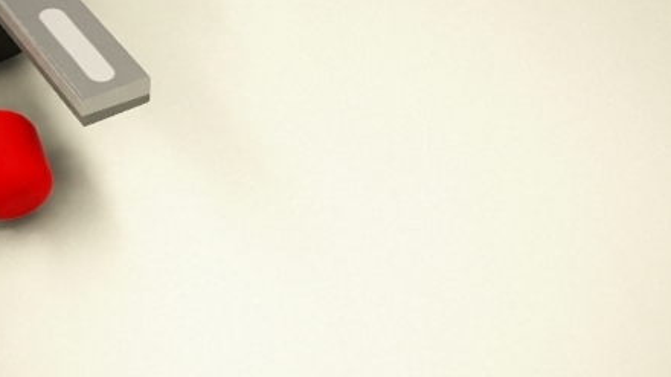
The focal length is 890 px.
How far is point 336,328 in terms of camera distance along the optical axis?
0.326 metres

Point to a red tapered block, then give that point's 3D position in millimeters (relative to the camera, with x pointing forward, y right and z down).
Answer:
(11, 162), at (305, -113, -9)

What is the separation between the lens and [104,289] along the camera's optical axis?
31.6 cm

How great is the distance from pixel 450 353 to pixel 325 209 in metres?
0.076

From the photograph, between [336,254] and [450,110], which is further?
[450,110]

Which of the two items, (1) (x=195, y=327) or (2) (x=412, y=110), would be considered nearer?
(1) (x=195, y=327)

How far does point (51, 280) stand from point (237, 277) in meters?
0.067

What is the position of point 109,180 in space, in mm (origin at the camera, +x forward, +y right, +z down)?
(346, -89, -3)

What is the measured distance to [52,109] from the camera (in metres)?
0.363

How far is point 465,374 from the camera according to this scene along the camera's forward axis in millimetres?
325

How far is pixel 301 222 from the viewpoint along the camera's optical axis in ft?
1.158

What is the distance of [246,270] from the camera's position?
0.333 meters

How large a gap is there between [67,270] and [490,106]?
20.8cm

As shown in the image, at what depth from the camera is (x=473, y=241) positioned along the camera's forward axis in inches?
14.35

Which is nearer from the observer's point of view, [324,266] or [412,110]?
[324,266]

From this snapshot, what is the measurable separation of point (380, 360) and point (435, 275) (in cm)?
4.6

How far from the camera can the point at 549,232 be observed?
376mm

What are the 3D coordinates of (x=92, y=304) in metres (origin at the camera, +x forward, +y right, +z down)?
(0.311, -0.087, 0.041)
